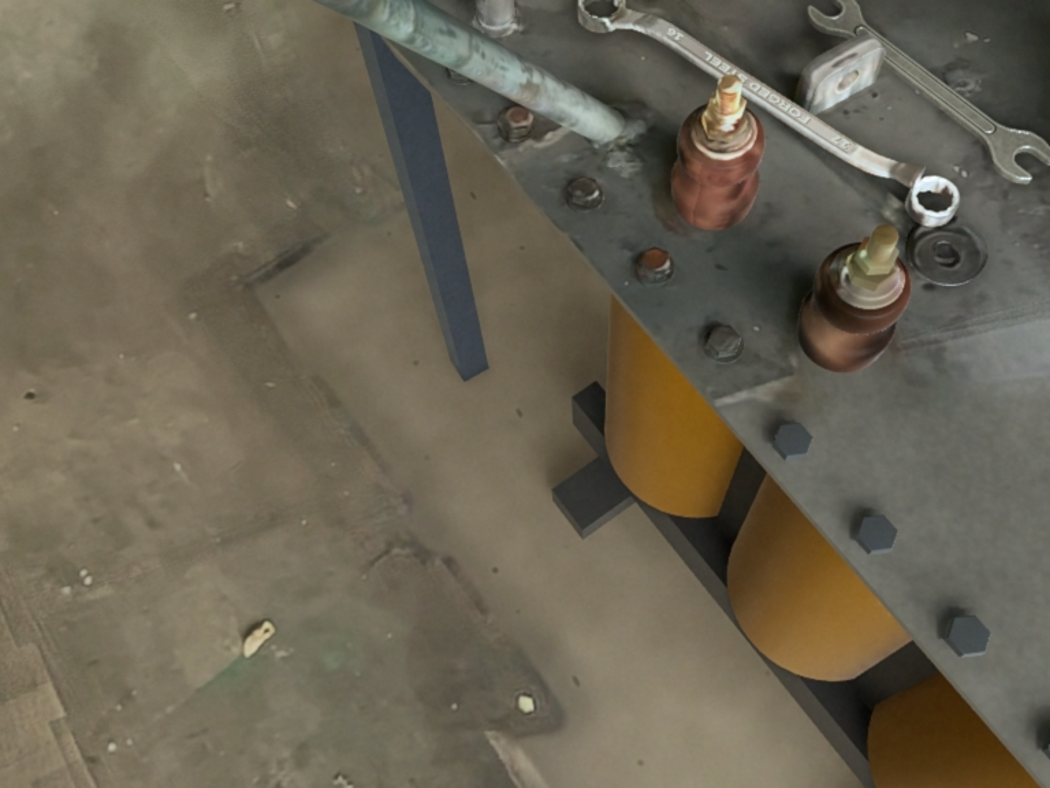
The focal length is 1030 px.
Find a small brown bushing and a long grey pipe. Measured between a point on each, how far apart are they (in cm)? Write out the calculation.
Small brown bushing: pixel (859, 307), depth ~ 50.9 cm
Long grey pipe: pixel (461, 41), depth ~ 48.3 cm
Difference across the image ~ 22.9 cm
Depth difference = 50.9 - 48.3 = 2.6 cm
Distance = sqrt(difference across the image**2 + depth difference**2) = sqrt(22.9**2 + 2.6**2) = 23.0 cm
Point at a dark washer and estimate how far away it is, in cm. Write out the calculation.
Location: (920, 246)
Opposite edges: (905, 254), (984, 254)
Size in the image = 984 - 905 = 79 px
Real size ~ 4.4 cm
Depth = focal length * real size / size in the image = 1030 * 4.4 / 79 = 57.4 cm
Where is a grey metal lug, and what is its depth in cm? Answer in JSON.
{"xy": [825, 84], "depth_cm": 61.1}
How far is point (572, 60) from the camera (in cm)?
66.4
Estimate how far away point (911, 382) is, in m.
0.561
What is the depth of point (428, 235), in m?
1.158
